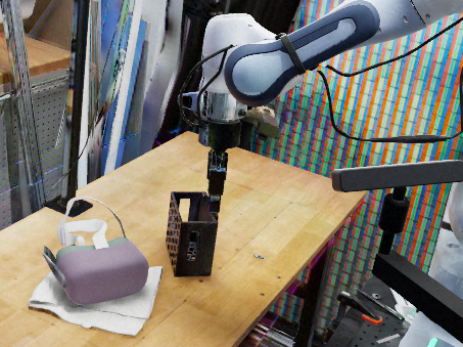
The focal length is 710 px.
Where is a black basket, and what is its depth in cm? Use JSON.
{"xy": [195, 237], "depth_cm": 161.8}
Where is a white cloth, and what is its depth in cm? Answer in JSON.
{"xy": [133, 306], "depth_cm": 136.9}
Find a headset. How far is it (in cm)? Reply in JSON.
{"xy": [98, 264], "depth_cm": 132.8}
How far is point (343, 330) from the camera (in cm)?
145.2
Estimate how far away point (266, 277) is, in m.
1.544
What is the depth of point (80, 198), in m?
1.493
